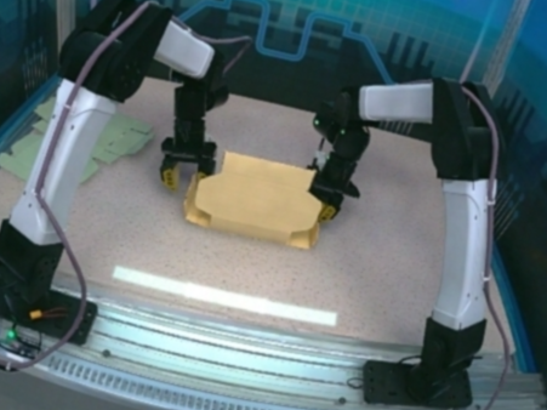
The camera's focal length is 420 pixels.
Distance of the spot at pixel (266, 218) relative to the yellow cardboard box at (269, 186)?
A: 14.7 centimetres
B: 7.3 centimetres

B

Say how far the spot at pixel (518, 159) is from the spot at pixel (244, 233).
A: 47.8 centimetres
B: 70.3 centimetres

B

Of the spot at pixel (255, 123) and the yellow cardboard box at (269, 186), which is a longer way from the camera?
A: the spot at pixel (255, 123)
B: the yellow cardboard box at (269, 186)

A

